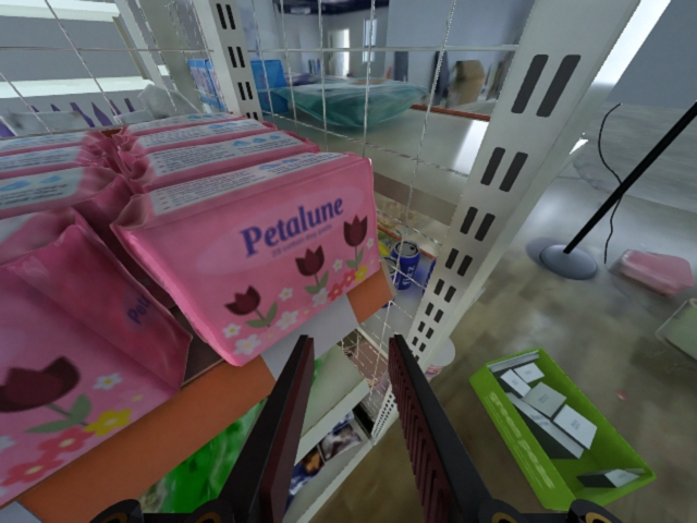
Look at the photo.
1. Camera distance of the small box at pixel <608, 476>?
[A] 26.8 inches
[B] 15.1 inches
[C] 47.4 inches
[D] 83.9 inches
A
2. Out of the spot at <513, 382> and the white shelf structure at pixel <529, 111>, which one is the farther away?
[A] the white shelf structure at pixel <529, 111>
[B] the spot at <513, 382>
B
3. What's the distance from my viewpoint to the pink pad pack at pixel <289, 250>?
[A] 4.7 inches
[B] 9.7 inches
A
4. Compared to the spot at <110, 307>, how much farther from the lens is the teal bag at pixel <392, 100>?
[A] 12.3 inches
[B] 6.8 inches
B
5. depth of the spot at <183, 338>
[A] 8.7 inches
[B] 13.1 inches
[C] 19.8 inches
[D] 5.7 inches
D
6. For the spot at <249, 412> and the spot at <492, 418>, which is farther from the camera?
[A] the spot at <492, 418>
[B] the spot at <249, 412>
A
